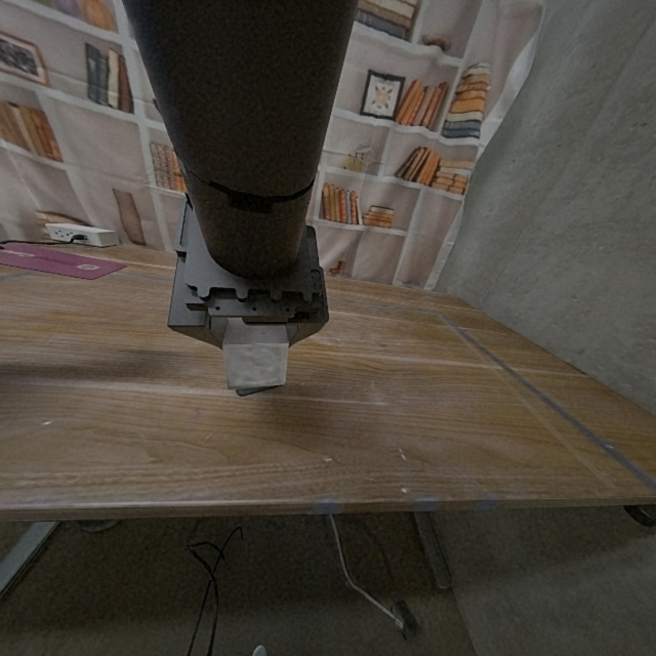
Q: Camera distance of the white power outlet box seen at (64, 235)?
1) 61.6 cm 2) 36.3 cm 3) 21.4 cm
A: 1) 61.6 cm
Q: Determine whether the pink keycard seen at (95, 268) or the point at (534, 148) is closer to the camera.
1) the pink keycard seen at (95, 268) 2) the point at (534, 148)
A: 1) the pink keycard seen at (95, 268)
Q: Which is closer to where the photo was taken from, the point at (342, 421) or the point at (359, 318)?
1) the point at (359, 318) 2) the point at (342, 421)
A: 2) the point at (342, 421)
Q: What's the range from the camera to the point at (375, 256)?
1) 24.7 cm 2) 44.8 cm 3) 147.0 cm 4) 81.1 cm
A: 4) 81.1 cm
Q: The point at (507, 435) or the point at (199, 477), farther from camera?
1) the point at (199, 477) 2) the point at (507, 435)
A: 2) the point at (507, 435)
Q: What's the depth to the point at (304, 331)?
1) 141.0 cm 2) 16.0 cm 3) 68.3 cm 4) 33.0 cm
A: 2) 16.0 cm
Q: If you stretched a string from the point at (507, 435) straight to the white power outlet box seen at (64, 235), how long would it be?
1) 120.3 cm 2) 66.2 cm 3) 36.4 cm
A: 1) 120.3 cm
